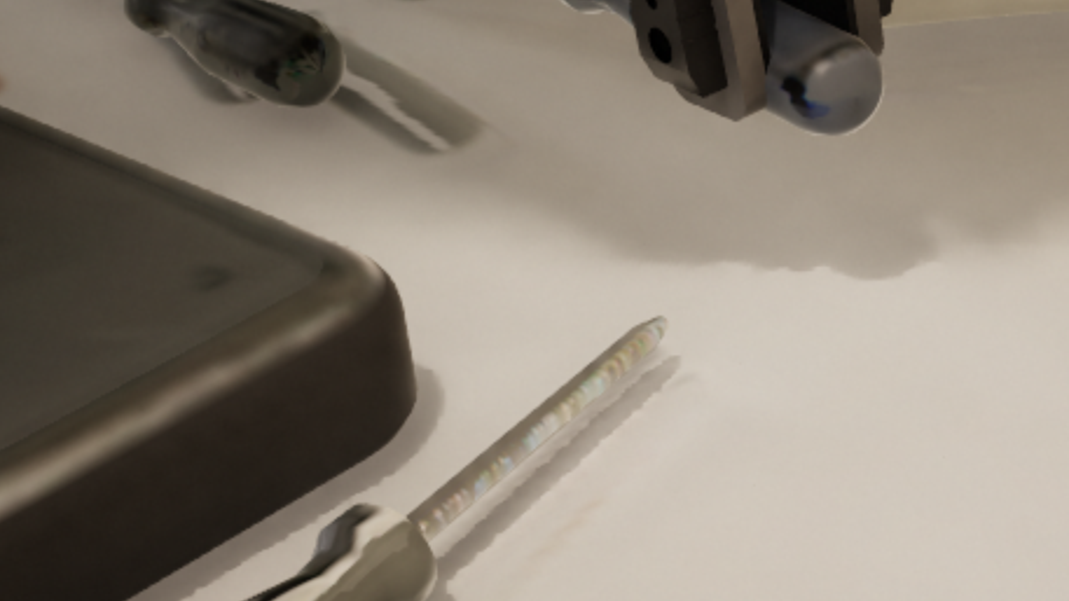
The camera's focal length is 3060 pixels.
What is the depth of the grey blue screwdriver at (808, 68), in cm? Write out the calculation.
Physical size ≈ 1.8 cm
Endpoints: (784, 121), (830, 24)
Size in the image = √((830 - 784)² + (121 - 24)²) = 107 px
Distance = focal length · physical size / size in the image = 3060 · 1.8 / 107 = 51.5 cm
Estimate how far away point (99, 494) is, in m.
0.45
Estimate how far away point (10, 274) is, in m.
0.49
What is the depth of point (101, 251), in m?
0.50
